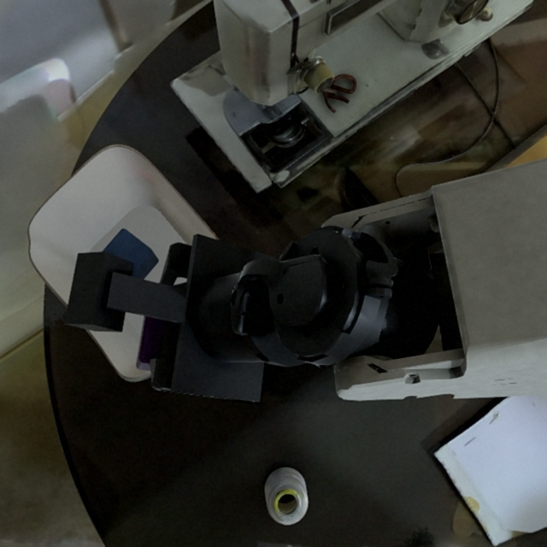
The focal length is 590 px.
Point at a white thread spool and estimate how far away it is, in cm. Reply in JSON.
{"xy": [288, 478], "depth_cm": 57.1}
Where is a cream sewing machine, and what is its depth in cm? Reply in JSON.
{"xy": [379, 50], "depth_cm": 69.3}
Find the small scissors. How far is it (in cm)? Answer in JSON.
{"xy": [328, 92], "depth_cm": 67.6}
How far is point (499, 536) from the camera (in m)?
0.641
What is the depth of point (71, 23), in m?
0.673
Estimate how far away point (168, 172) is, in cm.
73.4
